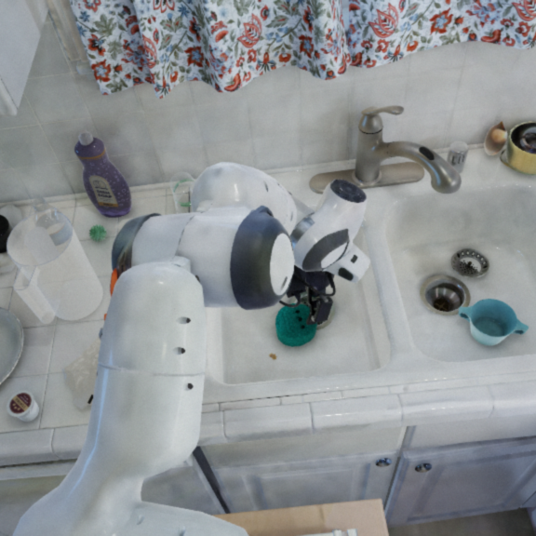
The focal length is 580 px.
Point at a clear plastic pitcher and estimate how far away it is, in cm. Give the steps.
Position in the image: (60, 293)
Endpoints: (24, 218), (73, 319)
Apparent size = √((73 - 24)² + (319 - 218)²) = 112 px
True size ≈ 22.8 cm
Distance = focal length · true size / apparent size = 580 · 22.8 / 112 = 118.1 cm
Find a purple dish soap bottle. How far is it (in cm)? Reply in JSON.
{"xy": [100, 184], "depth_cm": 128.3}
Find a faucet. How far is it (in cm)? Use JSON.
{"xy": [368, 149], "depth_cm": 123.5}
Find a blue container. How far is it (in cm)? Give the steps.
Position in the image: (497, 321)
Endpoints: (485, 298), (501, 341)
Apparent size = √((501 - 485)² + (341 - 298)²) = 46 px
True size ≈ 9.8 cm
Distance = focal length · true size / apparent size = 580 · 9.8 / 46 = 123.6 cm
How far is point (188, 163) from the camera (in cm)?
135.5
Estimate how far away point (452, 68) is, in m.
1.187
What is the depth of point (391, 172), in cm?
133.1
